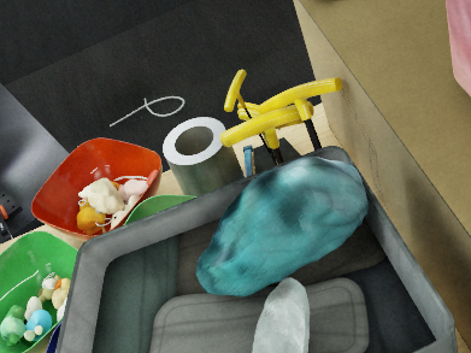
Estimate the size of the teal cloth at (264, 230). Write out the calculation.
Actual size ≈ 19.9 cm
Opposite edges: (196, 269), (360, 177)
Size in pixels = √((360 - 196)² + (269 - 177)²) = 188 px
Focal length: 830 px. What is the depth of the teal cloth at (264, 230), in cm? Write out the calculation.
Distance from the camera = focal length × actual size / size in pixels = 830 × 19.9 / 188 = 87.9 cm
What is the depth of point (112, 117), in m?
3.08
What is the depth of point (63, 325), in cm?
89.0
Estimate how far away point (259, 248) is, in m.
0.83
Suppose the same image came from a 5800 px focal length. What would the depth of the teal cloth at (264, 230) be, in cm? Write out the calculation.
Distance from the camera = focal length × actual size / size in pixels = 5800 × 19.9 / 188 = 613.9 cm
